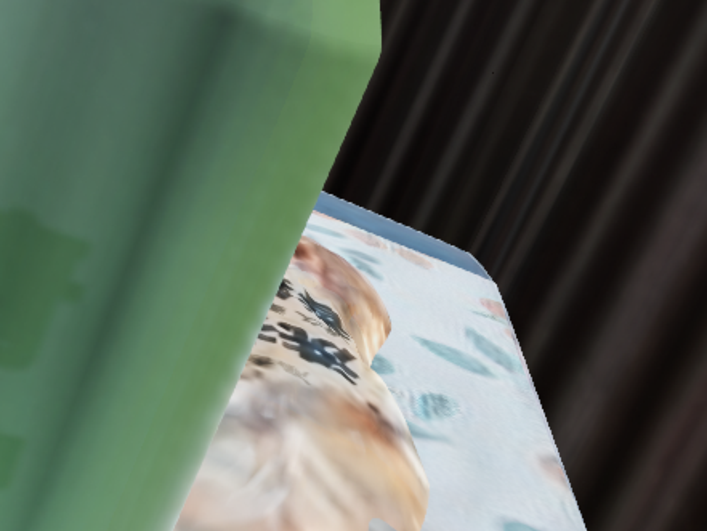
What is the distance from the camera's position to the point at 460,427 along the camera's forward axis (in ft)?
1.304

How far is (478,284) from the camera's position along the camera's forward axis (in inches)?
22.46

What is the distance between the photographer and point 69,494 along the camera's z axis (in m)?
0.124

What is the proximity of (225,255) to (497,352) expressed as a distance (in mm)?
377

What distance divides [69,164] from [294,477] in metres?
0.167

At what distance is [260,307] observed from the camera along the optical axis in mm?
134

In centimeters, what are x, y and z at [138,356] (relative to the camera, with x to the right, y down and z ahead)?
(-2.1, 0.9, 12.1)

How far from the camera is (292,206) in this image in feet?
0.417

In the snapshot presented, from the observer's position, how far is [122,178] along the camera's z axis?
11.2cm

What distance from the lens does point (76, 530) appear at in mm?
127

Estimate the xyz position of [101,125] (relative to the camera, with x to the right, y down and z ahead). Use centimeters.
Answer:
(-2.3, -1.2, 11.0)

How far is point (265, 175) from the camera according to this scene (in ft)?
0.395

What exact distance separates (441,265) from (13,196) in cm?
47.0
